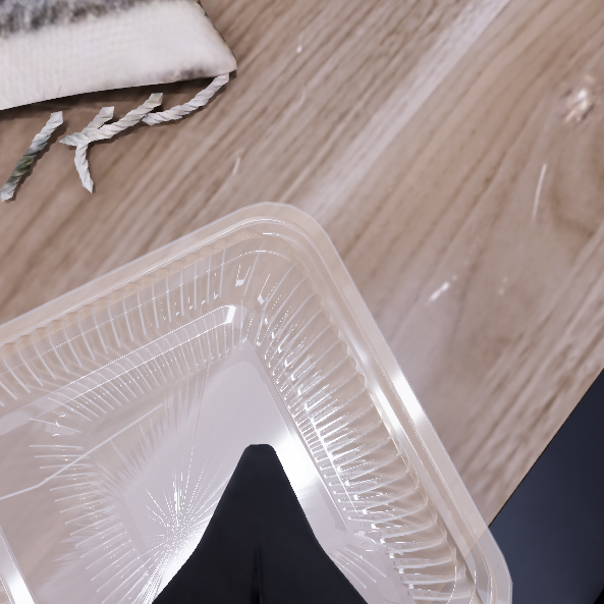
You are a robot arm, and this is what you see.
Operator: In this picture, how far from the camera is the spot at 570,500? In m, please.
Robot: 0.813 metres.
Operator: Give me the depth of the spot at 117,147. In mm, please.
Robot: 216 millimetres.
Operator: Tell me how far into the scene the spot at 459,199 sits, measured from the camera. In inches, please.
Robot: 8.7 inches.
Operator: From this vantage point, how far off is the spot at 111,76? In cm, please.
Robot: 20.5 centimetres.
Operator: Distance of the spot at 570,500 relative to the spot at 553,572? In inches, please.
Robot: 3.8 inches.
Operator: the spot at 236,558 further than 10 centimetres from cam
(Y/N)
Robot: N.
